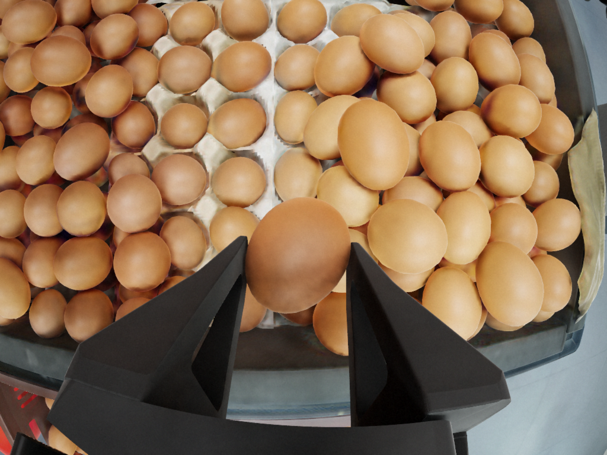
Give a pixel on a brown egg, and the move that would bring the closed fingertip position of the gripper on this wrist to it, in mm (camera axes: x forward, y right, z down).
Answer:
[292,242], offset (-19, -2, -4)

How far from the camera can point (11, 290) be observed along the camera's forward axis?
152 mm

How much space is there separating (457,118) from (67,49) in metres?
0.291

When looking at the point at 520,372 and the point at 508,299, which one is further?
the point at 520,372

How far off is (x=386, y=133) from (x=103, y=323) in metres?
0.233

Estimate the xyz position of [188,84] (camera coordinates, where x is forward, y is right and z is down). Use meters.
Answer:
(0.221, -0.095, -0.118)

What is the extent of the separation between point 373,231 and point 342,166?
4.9 cm

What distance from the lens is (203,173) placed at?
0.750 ft

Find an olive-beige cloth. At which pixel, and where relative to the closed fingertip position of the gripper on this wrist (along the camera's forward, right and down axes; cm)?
[592,186], offset (5.6, 24.5, -4.3)

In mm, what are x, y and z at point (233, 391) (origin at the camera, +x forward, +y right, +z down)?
(179, -46, 109)

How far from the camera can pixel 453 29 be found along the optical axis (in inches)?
7.49

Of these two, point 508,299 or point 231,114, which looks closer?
point 508,299

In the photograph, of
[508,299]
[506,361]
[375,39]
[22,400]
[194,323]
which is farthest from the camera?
[22,400]

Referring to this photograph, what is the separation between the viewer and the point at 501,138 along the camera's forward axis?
172 mm

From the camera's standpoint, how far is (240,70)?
0.211 metres

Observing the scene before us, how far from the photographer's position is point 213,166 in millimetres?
240

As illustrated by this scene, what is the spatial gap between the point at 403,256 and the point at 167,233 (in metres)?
0.175

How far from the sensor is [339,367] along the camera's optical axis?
185 millimetres

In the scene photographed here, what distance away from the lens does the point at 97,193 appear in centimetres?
19.0
